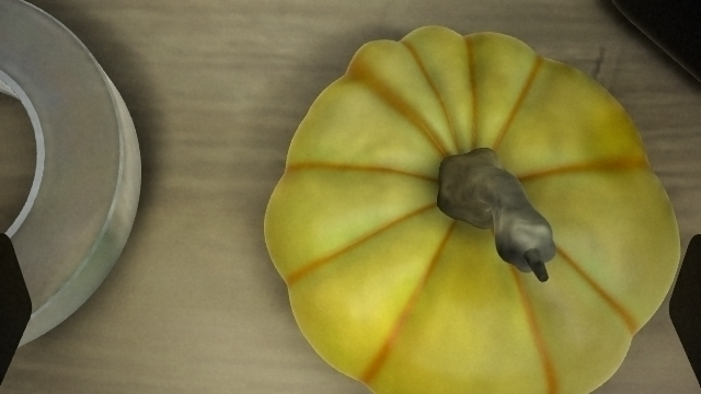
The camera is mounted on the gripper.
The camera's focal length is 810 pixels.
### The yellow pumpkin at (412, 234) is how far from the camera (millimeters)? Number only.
234

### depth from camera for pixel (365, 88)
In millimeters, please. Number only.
251

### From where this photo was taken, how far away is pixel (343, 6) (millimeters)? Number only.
320

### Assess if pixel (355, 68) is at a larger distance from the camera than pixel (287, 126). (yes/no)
no

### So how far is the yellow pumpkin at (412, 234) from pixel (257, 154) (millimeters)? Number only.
94

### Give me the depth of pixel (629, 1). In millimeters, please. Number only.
303

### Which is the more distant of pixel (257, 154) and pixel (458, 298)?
pixel (257, 154)

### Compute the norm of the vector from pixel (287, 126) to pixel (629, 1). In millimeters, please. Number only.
137

